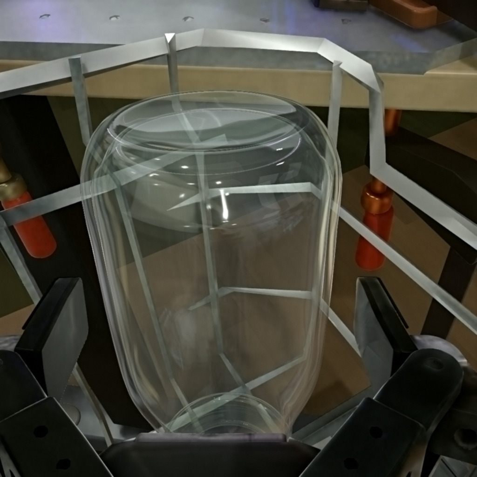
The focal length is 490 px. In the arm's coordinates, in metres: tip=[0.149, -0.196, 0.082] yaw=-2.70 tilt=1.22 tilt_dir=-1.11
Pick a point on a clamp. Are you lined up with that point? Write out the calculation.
Clamp: pixel (39, 232)
Spot straight below the gripper: (239, 397)
Error right in the image ≈ -0.153 m
Error up in the image ≈ 0.152 m
Image right, in the arm's axes = (cos(yaw), sin(yaw)) = (cos(-2.70), sin(-2.70)) = (-0.904, -0.427)
Image up, in the arm's axes = (-sin(yaw), cos(yaw)) = (0.427, -0.904)
Move = error right * image right + error up * image up = -0.153 * (-0.904, -0.427) + 0.152 * (0.427, -0.904) = (0.203, -0.072) m
Target = tip + move = (0.149, -0.196) + (0.203, -0.072) = (0.352, -0.268) m
Length of the move = sqrt(0.203^2 + (-0.072)^2) = 0.215 m
Lined up (within 0.02 m)? 0.215 >= 0.02, so no
